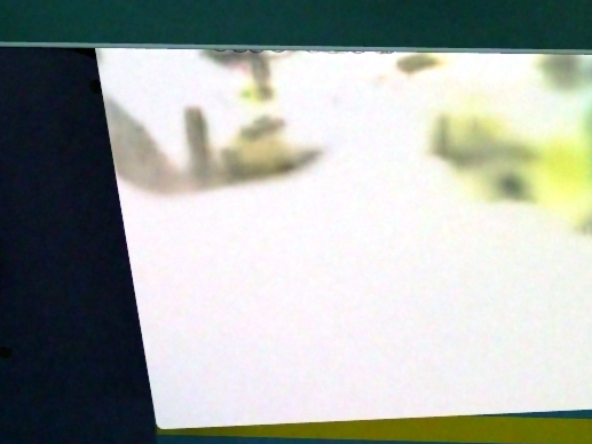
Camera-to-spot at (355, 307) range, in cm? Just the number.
76.7
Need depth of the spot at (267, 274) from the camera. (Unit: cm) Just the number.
76.1
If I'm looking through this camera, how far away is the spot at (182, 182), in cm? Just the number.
73.6
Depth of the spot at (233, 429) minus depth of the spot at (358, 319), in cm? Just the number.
50.6
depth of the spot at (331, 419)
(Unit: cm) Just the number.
80.8
